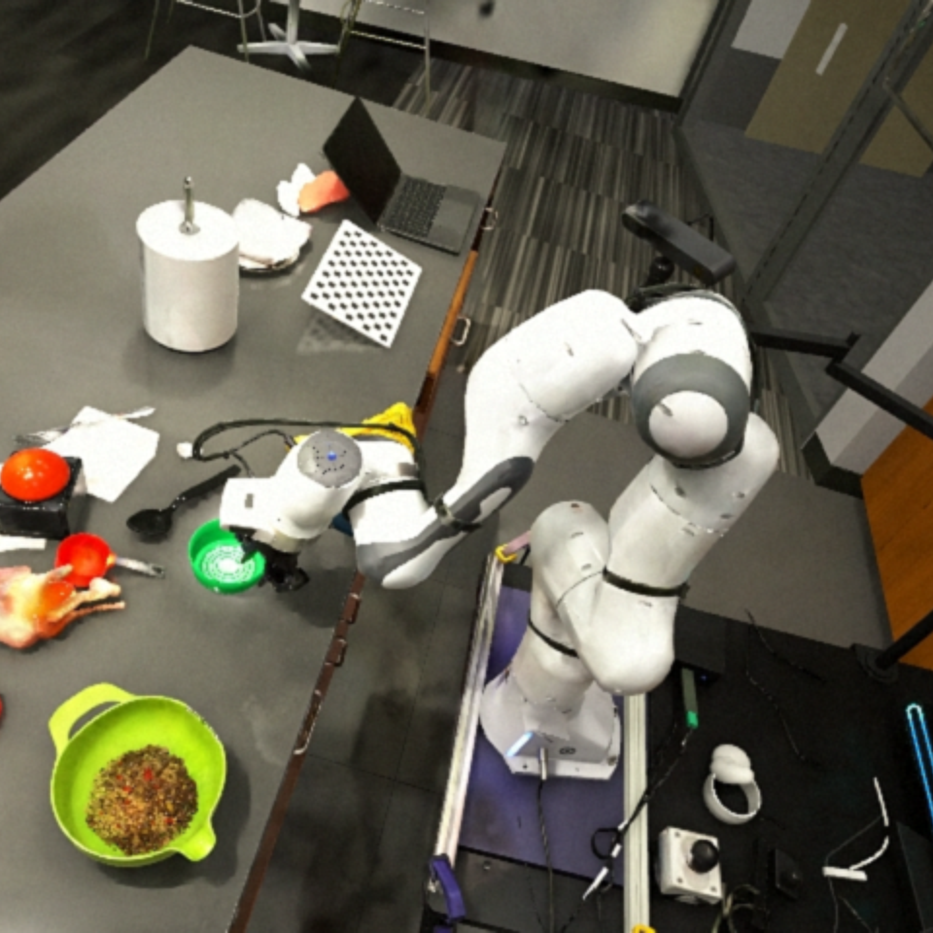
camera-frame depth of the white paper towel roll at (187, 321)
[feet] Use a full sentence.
The camera depth at the white paper towel roll at (187, 321) is 4.8 ft.
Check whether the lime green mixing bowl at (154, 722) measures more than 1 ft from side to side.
nope
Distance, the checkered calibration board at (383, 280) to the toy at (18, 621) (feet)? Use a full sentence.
Measured in 3D, the distance from the checkered calibration board at (383, 280) to the toy at (18, 621) is 3.3 ft.
